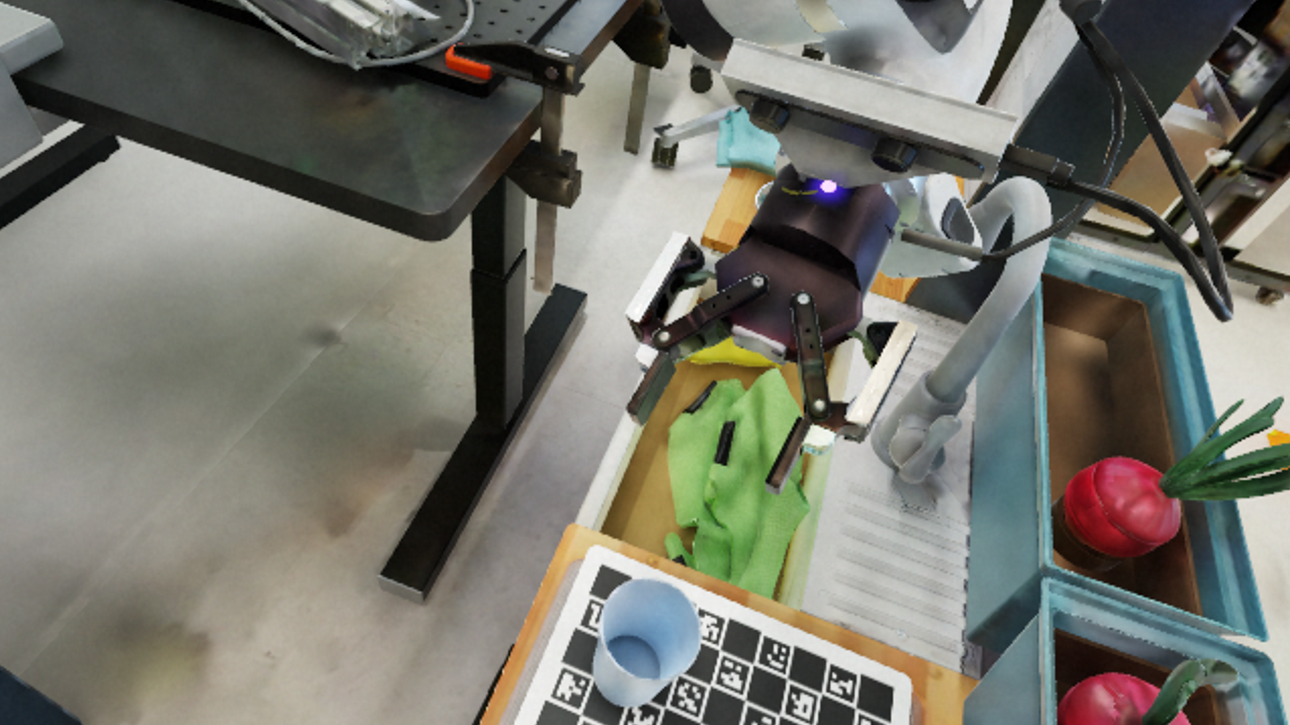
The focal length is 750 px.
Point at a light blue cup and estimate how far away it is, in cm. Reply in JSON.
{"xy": [653, 636], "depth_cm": 40.7}
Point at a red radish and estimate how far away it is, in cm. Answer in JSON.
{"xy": [1124, 507], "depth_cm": 38.1}
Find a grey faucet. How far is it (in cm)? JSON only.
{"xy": [981, 327], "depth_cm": 47.6}
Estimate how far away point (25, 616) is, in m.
0.939
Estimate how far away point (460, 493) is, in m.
1.079
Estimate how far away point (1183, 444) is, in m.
0.425
